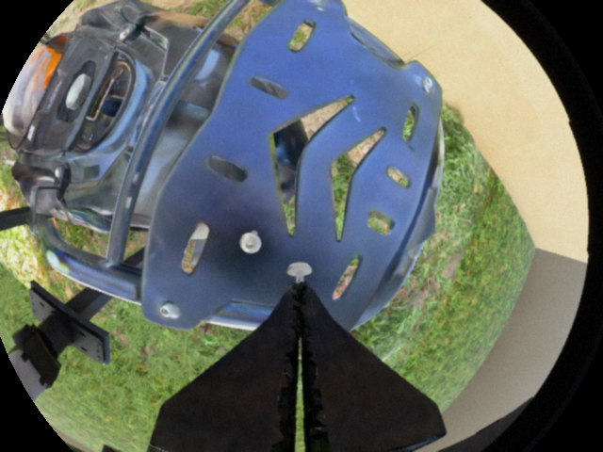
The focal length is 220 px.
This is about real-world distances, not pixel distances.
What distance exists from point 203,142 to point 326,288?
0.117 meters

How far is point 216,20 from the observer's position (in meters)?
0.099

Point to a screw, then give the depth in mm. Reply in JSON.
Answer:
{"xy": [297, 271], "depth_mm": 98}

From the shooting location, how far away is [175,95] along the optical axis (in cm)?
10.8

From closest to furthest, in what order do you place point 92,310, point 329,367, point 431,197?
point 329,367 < point 431,197 < point 92,310

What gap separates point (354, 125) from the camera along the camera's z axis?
0.416 ft

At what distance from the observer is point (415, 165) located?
0.143 metres

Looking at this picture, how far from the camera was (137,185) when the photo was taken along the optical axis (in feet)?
0.368

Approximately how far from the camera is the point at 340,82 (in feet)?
0.392

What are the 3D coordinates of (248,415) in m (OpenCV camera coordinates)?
(-0.008, 0.029, 0.025)

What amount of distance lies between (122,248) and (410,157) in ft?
0.696

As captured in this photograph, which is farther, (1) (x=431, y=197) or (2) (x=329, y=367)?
(1) (x=431, y=197)

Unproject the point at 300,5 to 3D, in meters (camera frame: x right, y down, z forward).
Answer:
(-0.001, -0.157, 0.101)

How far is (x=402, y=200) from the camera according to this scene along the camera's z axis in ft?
0.473

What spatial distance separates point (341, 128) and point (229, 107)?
6.8 cm

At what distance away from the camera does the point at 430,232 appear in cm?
15.6

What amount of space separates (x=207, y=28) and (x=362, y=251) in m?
0.190

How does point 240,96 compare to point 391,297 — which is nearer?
point 240,96
